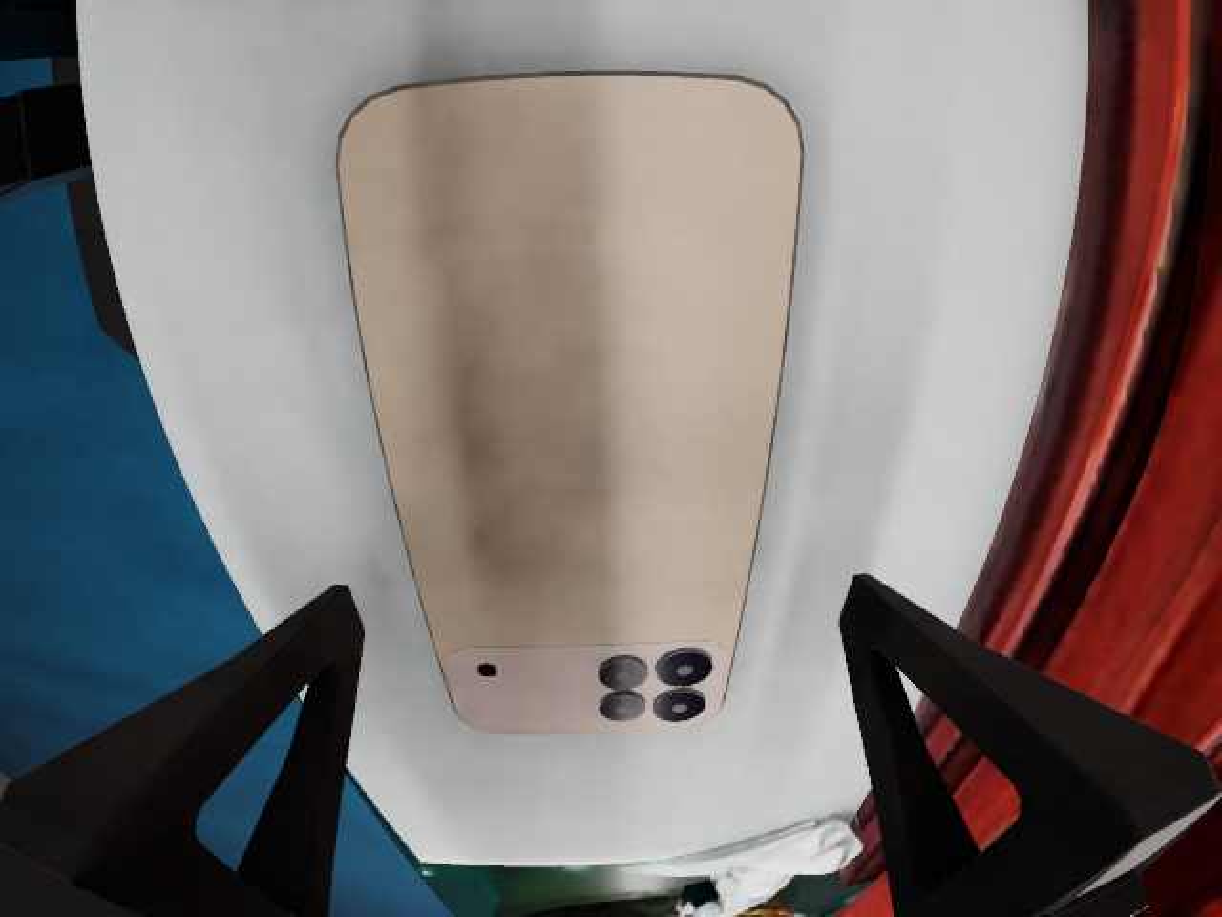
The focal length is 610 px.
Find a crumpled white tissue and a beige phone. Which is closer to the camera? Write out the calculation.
Crumpled white tissue: pixel (749, 874), depth ≈ 26.0 cm
Beige phone: pixel (541, 470), depth ≈ 11.9 cm
Compare the depths: 11.9 < 26.0
Closer: beige phone
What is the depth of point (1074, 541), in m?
0.119
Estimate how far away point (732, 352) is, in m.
0.107
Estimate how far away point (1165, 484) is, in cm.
8.9
